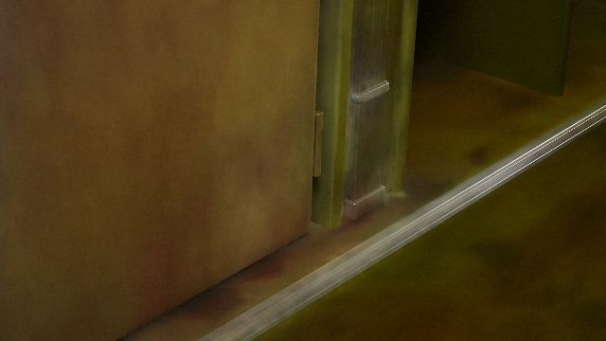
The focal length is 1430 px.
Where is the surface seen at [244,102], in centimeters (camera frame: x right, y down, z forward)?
(-1.8, -2.1, 45.2)

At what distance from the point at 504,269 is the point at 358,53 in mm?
90

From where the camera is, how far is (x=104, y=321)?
0.432 metres

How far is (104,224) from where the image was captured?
16.45 inches

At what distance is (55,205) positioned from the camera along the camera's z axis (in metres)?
0.399

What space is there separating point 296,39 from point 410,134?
0.431 feet

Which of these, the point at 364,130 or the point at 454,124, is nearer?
the point at 364,130

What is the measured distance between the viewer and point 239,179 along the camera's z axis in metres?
0.462

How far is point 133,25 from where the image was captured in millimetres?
401

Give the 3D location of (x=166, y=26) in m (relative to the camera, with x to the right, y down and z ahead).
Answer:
(-0.039, -0.042, 0.412)

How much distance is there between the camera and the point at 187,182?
1.451 ft

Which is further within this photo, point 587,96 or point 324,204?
point 587,96

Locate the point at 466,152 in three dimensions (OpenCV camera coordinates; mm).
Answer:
(65, -7, 571)

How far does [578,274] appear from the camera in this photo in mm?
495

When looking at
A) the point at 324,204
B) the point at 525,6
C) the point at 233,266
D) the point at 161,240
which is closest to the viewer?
the point at 161,240

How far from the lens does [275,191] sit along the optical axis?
48.0cm

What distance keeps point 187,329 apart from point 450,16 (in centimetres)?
25.2

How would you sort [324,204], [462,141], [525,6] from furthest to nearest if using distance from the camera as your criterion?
[525,6], [462,141], [324,204]

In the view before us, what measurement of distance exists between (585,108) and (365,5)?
0.553ft

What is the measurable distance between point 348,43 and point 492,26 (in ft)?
0.549

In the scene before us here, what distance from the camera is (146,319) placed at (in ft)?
1.467

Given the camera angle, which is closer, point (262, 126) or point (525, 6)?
point (262, 126)

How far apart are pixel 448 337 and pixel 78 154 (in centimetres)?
13.6
